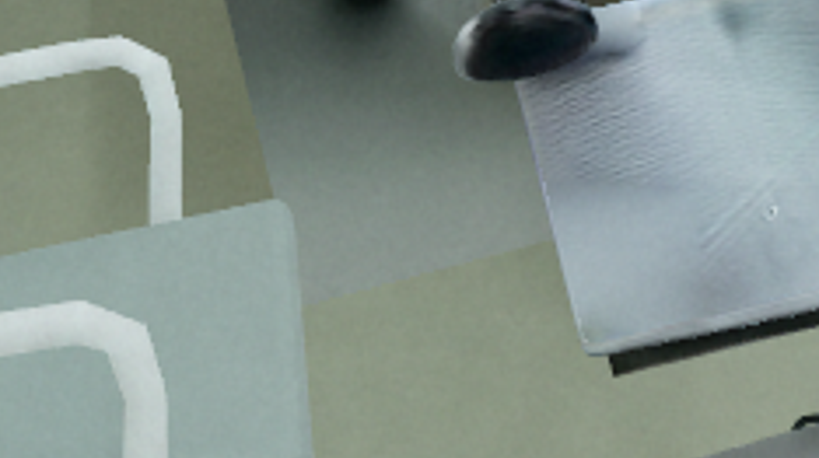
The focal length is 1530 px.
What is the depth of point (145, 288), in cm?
157.3
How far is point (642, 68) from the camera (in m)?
0.96
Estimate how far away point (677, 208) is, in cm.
82.1
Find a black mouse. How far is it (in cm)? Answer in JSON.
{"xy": [561, 33], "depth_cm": 97.8}
